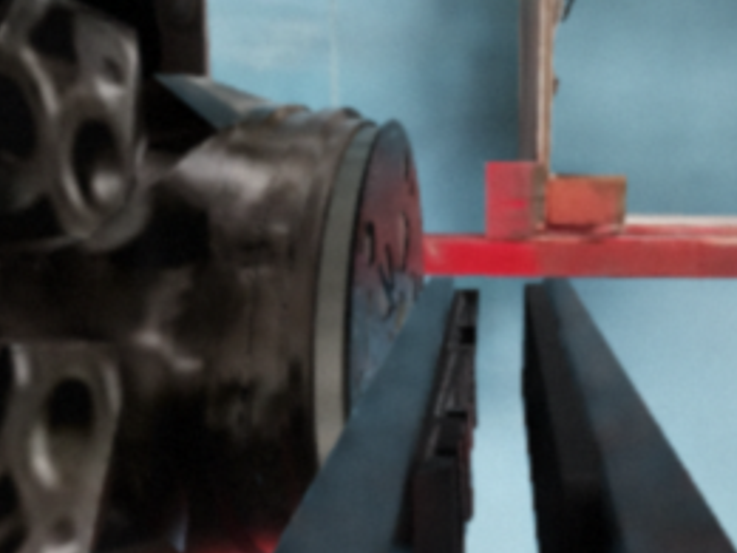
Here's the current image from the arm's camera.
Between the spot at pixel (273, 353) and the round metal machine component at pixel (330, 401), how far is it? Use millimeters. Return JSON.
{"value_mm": 14}
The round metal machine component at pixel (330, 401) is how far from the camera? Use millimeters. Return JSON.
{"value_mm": 109}
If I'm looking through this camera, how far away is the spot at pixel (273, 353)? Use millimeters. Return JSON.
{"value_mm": 107}
